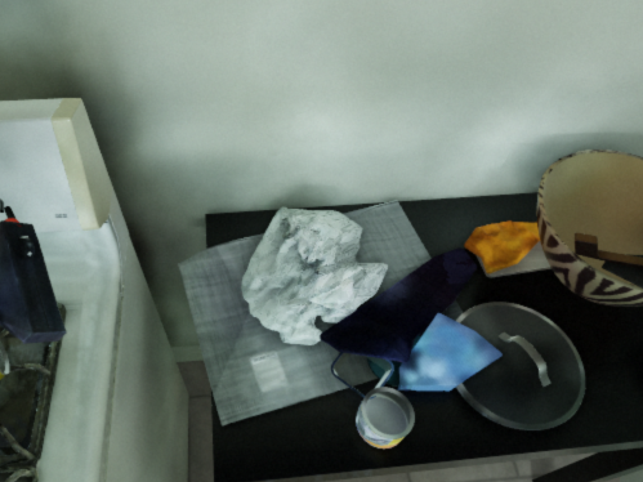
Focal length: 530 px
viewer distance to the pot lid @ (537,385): 871 millimeters.
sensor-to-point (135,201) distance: 989 millimeters.
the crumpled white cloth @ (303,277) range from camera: 894 millimeters.
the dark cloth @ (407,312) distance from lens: 939 millimeters.
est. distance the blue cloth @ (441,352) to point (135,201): 617 millimeters.
